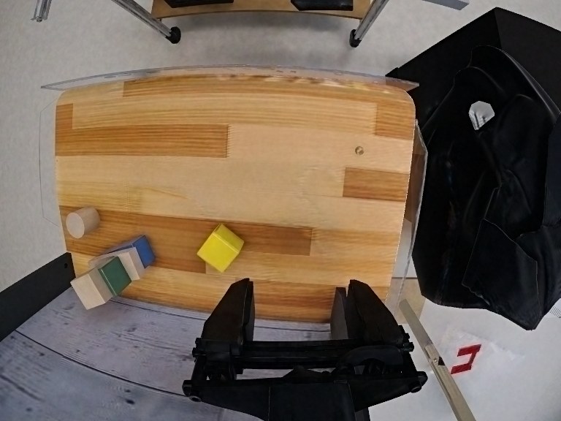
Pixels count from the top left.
Looking through the camera, the natural wooden block near (95, 292) is about two hundred four millimetres away.
Of pixel (369, 239) and the green cube near (116, 268), the one nearer the lens is the green cube near (116, 268).
The natural wooden plank near (131, 257) sits two hundred forty-four millimetres from the camera.
Pixel (283, 346) is at a depth of one hundred seventeen millimetres.
The yellow cube near (220, 255) lies at roughly two hundred fifty-three millimetres from the camera.
Seen from the camera, the wooden cylinder near (75, 221) lies at a depth of two hundred fifty-three millimetres.
